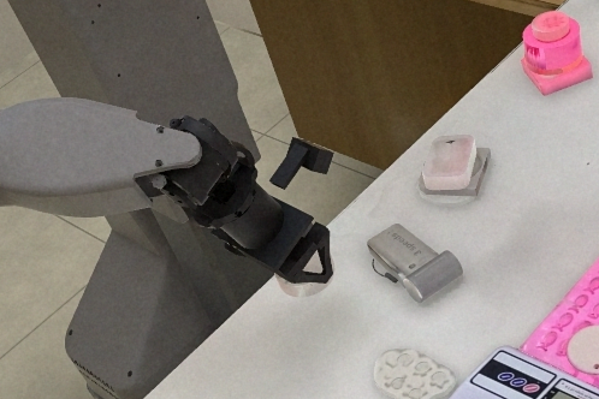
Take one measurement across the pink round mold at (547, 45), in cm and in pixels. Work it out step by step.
Actual size ≈ 7.4 cm
Edge pixels: (524, 49), (580, 40)
Apparent size = √((580 − 524)² + (49 − 40)²) = 57 px
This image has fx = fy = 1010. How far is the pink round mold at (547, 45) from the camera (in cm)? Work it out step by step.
Distance from the camera = focal length × actual size ÷ apparent size = 1010 × 7.4 ÷ 57 = 131.1 cm
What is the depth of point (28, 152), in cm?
87.7
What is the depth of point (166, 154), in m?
0.882
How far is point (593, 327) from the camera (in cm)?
104.7
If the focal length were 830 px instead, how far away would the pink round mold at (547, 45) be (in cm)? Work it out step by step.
Distance from the camera = focal length × actual size ÷ apparent size = 830 × 7.4 ÷ 57 = 107.8 cm
